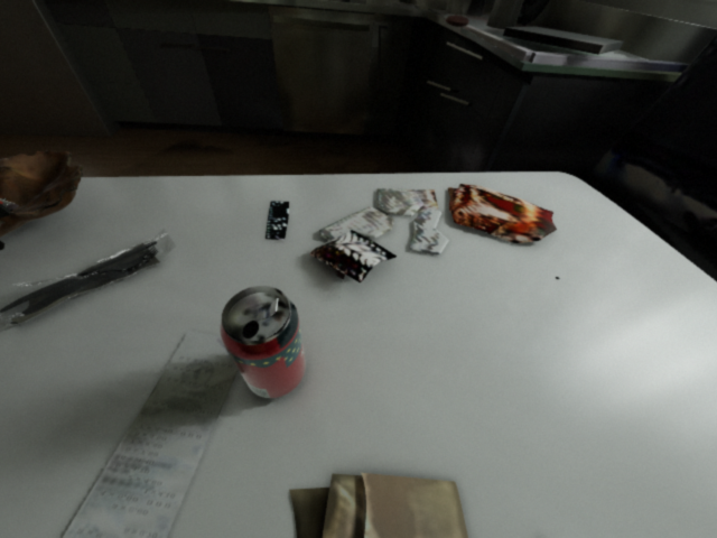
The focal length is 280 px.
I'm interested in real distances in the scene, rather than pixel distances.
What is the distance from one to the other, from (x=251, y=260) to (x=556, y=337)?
44.8 centimetres

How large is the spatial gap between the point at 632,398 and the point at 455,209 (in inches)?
14.38

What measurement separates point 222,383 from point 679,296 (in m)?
0.683

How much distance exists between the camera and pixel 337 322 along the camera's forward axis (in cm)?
36.8

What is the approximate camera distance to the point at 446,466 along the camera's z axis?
10.69 inches

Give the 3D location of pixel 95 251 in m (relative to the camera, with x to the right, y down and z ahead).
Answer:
(-0.396, -0.026, 0.413)

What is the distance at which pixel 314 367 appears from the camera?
1.067 feet

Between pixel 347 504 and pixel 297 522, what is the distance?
45mm

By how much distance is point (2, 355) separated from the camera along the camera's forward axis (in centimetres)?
30.4

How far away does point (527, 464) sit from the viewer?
279 mm

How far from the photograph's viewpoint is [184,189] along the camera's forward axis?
0.533 metres

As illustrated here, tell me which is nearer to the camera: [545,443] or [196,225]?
[545,443]

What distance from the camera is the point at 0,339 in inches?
12.42

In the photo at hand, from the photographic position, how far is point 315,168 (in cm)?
205.1

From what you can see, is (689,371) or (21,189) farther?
(21,189)

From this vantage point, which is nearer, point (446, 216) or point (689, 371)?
point (689, 371)

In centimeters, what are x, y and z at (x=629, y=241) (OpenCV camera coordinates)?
(51.6, -5.3, 53.9)
